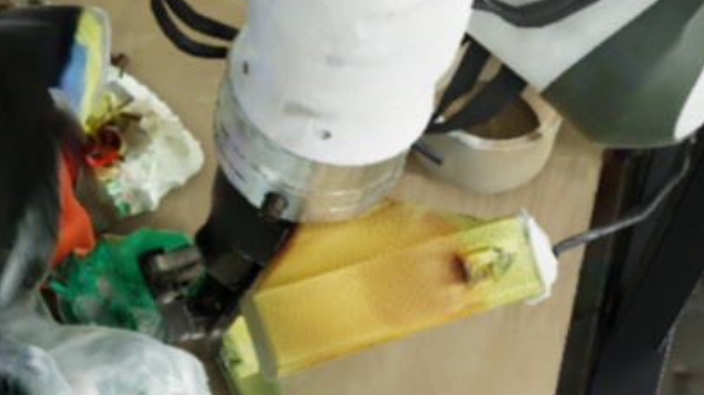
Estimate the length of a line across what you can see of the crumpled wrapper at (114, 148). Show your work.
True size ≈ 6.3 cm
Opposite edges: (88, 116), (158, 202)
Size in the image = √((158 − 88)² + (202 − 116)²) = 111 px
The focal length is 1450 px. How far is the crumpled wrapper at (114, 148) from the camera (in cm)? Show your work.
Distance from the camera = focal length × true size / size in the image = 1450 × 6.3 / 111 = 82.3 cm
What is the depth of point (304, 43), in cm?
54.0
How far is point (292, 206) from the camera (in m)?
0.62
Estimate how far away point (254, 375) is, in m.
0.79
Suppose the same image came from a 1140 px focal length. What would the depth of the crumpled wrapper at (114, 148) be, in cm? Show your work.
Distance from the camera = focal length × true size / size in the image = 1140 × 6.3 / 111 = 64.7 cm
